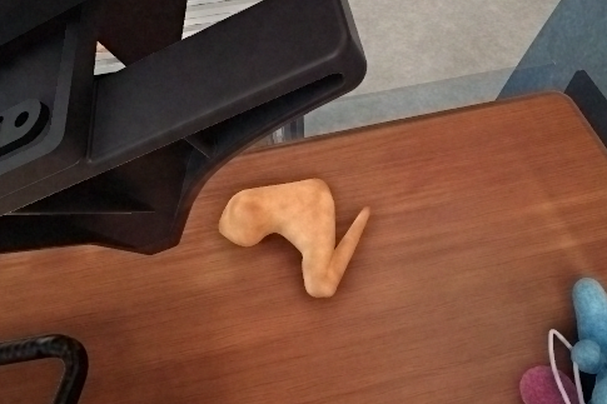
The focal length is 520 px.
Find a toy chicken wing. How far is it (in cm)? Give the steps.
Location: (285, 213)
Endpoints: (237, 193), (351, 257)
Size in the image = sqrt((351 - 237)^2 + (257 - 193)^2) = 131 px
Real size: about 6.2 cm
Depth = focal length * real size / size in the image = 520 * 6.2 / 131 = 24.6 cm
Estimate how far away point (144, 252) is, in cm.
17.1
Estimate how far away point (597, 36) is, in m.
0.324
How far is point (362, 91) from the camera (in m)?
1.187
